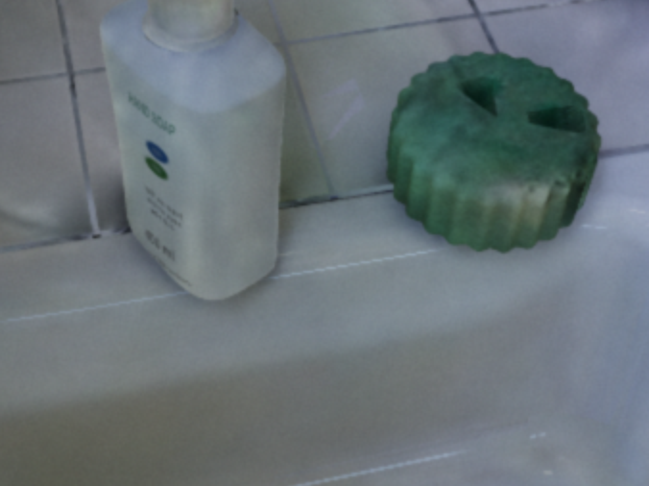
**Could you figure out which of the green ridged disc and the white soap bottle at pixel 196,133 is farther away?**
The green ridged disc

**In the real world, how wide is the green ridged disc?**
96 millimeters

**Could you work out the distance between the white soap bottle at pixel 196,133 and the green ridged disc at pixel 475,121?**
163 millimeters

